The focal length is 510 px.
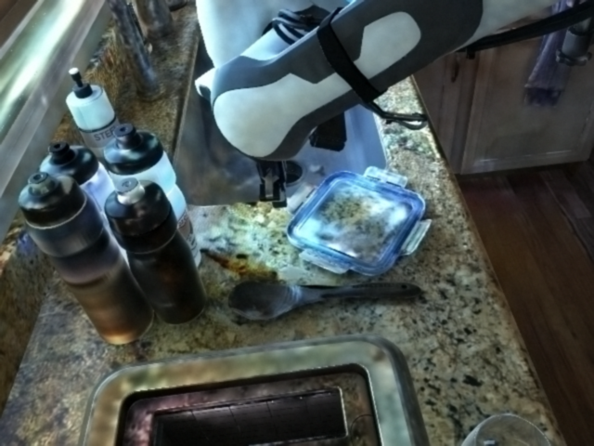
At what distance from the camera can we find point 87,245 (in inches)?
21.16

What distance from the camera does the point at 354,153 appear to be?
1274 mm

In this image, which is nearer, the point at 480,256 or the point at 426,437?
the point at 426,437

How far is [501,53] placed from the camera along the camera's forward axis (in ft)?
5.35

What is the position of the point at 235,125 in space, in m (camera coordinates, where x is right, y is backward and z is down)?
(-0.052, -0.429, -0.082)

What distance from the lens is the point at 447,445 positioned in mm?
530

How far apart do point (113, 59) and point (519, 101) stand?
4.437 feet

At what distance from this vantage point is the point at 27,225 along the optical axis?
0.52 meters

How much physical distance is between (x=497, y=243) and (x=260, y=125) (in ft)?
5.43

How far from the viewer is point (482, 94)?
1.73 meters

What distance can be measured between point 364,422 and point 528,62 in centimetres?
161.7

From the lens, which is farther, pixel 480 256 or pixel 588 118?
pixel 588 118

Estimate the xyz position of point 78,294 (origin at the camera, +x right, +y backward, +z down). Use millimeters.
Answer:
(-253, -584, 82)

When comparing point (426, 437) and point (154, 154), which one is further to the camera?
point (154, 154)

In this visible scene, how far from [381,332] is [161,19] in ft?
3.29

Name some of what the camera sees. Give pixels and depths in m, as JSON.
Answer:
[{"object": "black bottle", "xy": [150, 255], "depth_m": 0.567}, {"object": "clear kitchenware", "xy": [346, 214], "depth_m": 0.776}, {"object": "dark grey utensil", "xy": [246, 294], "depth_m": 0.686}]

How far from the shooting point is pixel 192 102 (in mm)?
1248

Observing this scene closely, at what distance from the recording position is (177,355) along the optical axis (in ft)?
2.10
